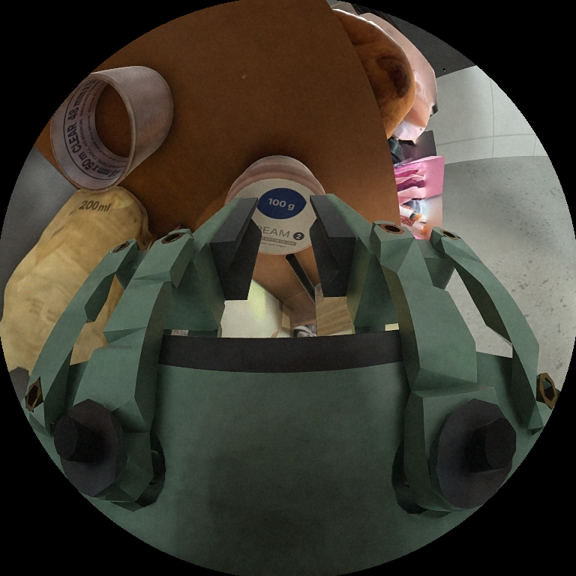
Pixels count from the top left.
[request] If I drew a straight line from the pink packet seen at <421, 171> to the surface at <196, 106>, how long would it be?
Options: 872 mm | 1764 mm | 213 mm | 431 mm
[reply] 431 mm
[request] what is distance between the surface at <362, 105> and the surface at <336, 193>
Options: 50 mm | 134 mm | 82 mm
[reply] 82 mm
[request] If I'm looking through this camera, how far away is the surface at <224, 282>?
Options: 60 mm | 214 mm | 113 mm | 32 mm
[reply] 60 mm
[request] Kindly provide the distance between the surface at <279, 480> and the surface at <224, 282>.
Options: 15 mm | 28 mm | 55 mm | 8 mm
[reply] 55 mm
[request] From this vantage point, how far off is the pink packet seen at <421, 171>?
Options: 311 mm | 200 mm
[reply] 311 mm
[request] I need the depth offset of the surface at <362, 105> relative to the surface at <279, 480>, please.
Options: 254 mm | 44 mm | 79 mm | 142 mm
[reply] 79 mm
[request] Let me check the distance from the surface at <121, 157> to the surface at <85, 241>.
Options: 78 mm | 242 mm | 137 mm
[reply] 78 mm
